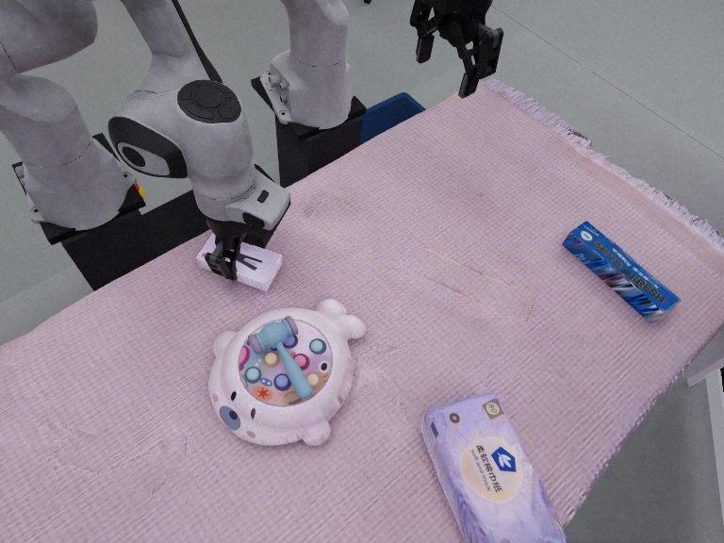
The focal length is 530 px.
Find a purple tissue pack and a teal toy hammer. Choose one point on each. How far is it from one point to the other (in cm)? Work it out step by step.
Purple tissue pack: pixel (504, 498), depth: about 65.5 cm
Teal toy hammer: pixel (273, 330), depth: about 76.2 cm
Difference in the image plane: about 36.3 cm
Depth difference = 76.2 - 65.5 = 10.7 cm
Distance = sqrt(difference in the image plane^2 + depth difference^2) = sqrt(36.3^2 + 10.7^2) = 37.8 cm
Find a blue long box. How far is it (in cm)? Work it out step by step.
Location: (607, 260)
Edges: (572, 230), (668, 313)
Size in pixels = sqrt((668 - 572)^2 + (313 - 230)^2) = 127 px
Actual size: about 21.2 cm
Depth = focal length * actual size / size in pixels = 530 * 21.2 / 127 = 88.5 cm
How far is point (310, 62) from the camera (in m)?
0.99
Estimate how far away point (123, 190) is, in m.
0.95
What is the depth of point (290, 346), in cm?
79.1
